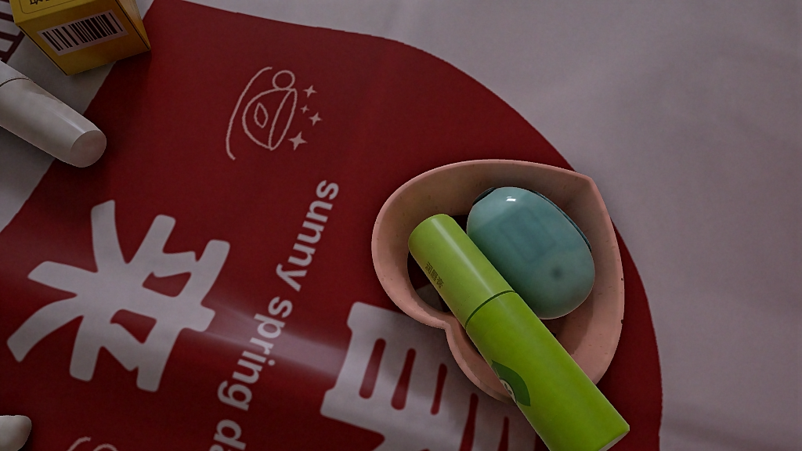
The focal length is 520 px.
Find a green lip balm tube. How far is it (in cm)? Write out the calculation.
Position in the image: (456, 287)
Edge pixels: (433, 284), (479, 249)
Size in the image = sqrt((479 - 433)**2 + (284 - 249)**2) = 58 px
Physical size ~ 1.6 cm
Depth = focal length * physical size / size in the image = 520 * 1.6 / 58 = 14.3 cm
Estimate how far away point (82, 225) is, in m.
0.167
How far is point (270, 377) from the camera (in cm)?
14.2
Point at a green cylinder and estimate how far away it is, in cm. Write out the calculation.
Position in the image: (534, 366)
Edge pixels: (515, 403), (570, 356)
Size in the image = sqrt((570 - 515)**2 + (403 - 356)**2) = 72 px
Physical size ~ 1.7 cm
Depth = focal length * physical size / size in the image = 520 * 1.7 / 72 = 12.3 cm
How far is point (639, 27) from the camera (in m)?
0.196
